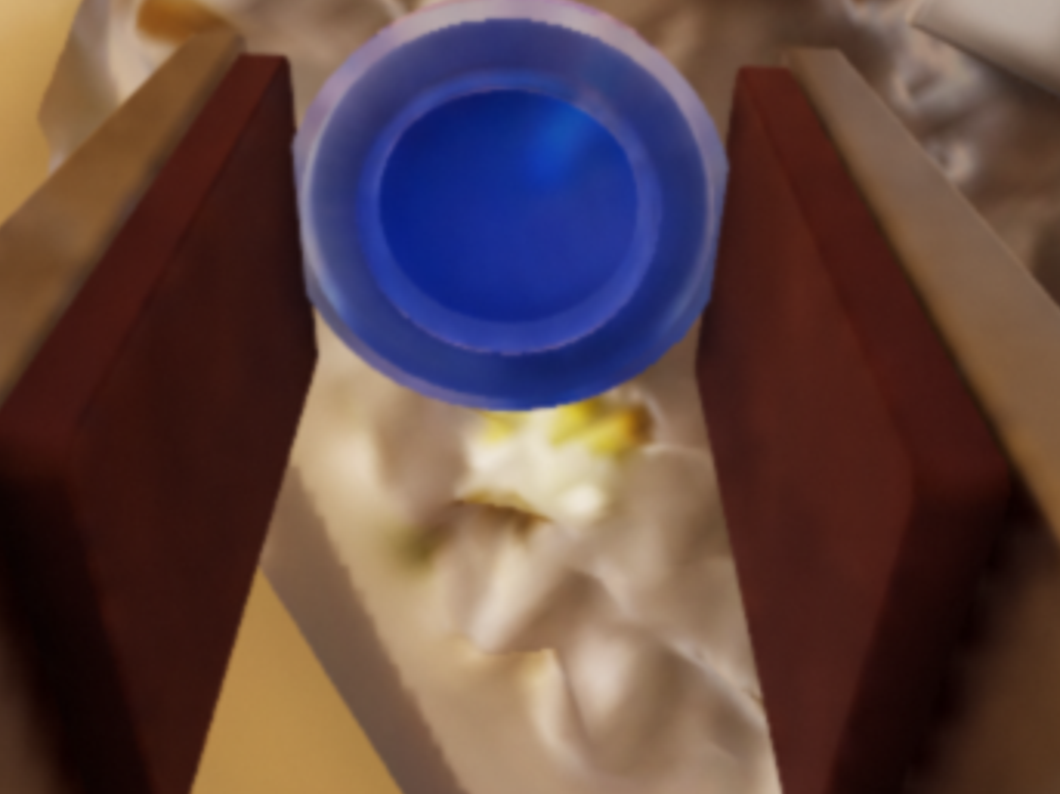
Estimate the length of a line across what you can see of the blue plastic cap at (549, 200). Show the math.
Real span ≈ 2.9 cm
Endpoints: (297, 200), (723, 200)
Span in pixels = 723 - 297 = 426 px
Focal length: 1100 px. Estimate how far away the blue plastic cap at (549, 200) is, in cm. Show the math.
Depth = focal length · real span / span in pixels = 1100 · 2.9 / 426 = 7.5 cm
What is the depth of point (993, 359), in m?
0.040
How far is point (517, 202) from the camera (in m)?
0.076
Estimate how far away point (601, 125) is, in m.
0.073
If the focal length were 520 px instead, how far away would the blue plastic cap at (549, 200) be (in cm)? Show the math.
Depth = focal length · real span / span in pixels = 520 · 2.9 / 426 = 3.5 cm
